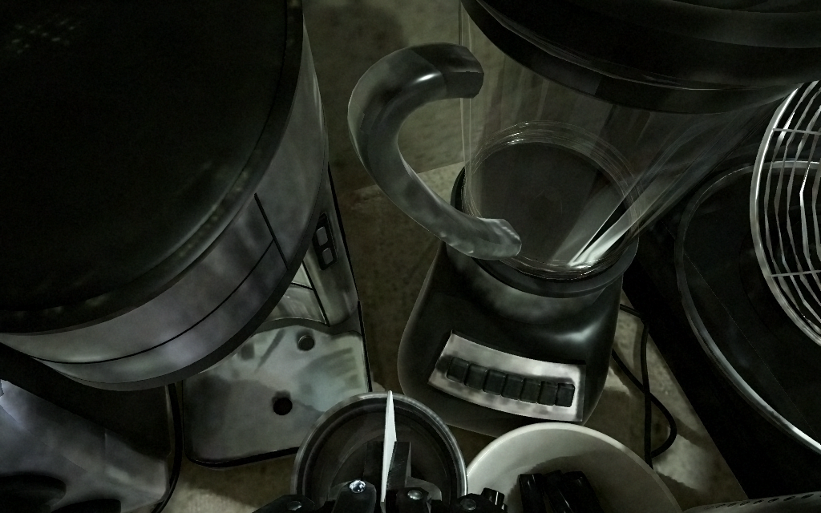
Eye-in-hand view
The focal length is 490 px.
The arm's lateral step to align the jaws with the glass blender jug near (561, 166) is 7.3cm right.
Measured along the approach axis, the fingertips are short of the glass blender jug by 1.5cm.
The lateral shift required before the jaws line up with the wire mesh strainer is 15.4cm right.
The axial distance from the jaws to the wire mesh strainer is 0.7cm.
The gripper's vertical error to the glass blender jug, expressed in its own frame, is 12.3cm up.
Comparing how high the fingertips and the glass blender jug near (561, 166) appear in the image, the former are lower.
